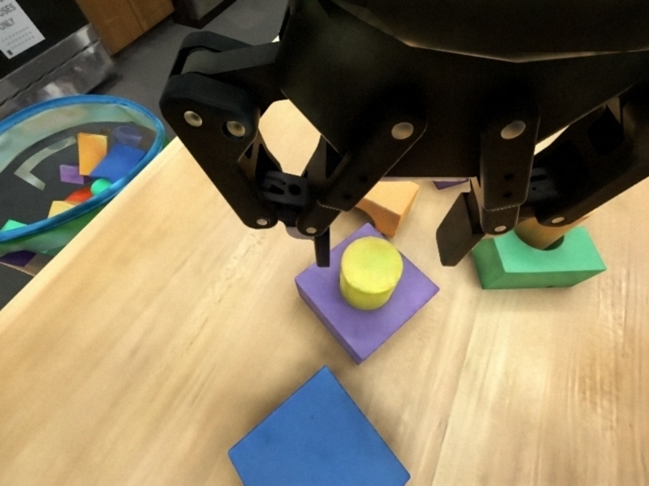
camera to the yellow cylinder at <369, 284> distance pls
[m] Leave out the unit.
0.177
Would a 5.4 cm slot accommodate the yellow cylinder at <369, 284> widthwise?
yes
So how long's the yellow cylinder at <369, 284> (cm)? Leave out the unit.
5.1
